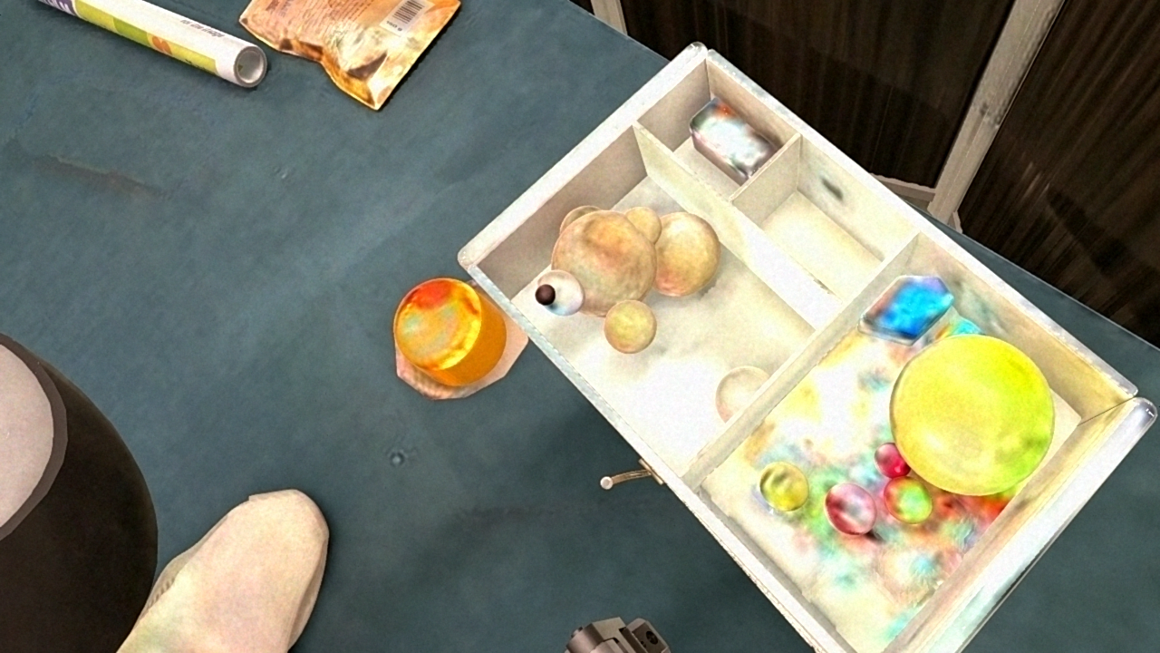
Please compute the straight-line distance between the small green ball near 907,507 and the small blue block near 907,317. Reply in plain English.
The segment joining the small green ball near 907,507 and the small blue block near 907,317 has a length of 6 centimeters.

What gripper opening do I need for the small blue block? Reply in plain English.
From the image, the width of the small blue block is estimated at 2 centimeters.

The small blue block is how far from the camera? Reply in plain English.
The small blue block sits 27 centimeters from the camera.

